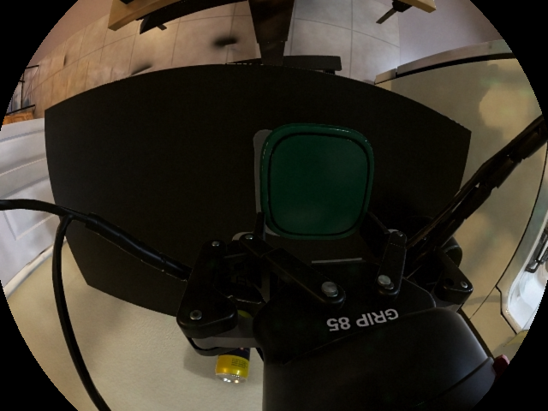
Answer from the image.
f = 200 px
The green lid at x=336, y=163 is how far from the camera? I'd say 5.2 in.
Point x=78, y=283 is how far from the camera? I'd say 14.0 in.
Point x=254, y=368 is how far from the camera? I'd say 11.6 in.
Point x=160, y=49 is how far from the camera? I'd say 27.7 in.
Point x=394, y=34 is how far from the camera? I'd say 25.9 in.
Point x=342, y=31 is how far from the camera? I'd say 27.0 in.
